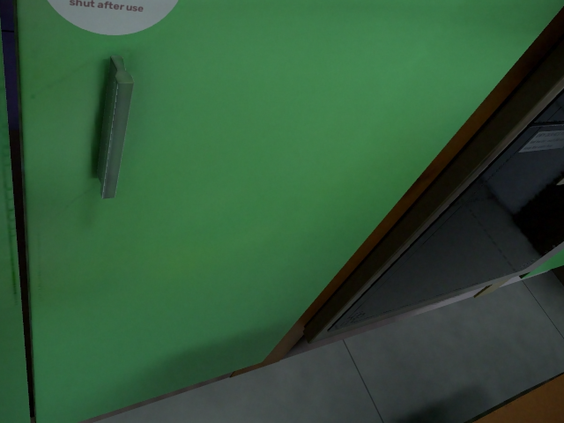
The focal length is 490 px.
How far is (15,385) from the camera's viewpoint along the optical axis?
1.451 feet

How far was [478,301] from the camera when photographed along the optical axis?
116.4 centimetres

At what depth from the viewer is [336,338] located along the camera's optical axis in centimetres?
93.4

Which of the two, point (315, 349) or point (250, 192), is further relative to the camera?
point (315, 349)

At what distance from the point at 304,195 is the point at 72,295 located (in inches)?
7.48

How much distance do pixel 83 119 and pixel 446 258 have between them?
553 millimetres

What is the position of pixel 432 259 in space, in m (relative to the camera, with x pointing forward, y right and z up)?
(0.644, 0.200, -0.064)

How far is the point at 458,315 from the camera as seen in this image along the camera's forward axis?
1.114 m

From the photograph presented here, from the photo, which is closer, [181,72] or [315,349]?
[181,72]

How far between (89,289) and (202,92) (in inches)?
7.68

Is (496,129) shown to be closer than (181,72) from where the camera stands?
No

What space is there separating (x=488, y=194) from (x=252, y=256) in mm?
272

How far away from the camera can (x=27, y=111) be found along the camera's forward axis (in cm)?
21.7

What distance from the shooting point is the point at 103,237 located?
12.55 inches

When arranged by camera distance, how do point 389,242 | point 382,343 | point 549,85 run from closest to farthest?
point 549,85 < point 389,242 < point 382,343

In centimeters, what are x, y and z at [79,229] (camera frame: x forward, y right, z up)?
(30.2, -12.5, -1.1)

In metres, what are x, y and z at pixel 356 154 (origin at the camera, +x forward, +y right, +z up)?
(0.364, 0.056, 0.043)

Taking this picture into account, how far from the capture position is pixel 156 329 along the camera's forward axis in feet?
1.576

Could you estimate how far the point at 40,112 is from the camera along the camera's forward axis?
0.724 ft

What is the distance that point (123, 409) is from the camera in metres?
0.731

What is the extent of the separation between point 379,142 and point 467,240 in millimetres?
335

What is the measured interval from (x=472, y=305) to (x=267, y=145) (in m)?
0.995

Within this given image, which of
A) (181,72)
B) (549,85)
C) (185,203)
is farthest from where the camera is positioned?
(549,85)
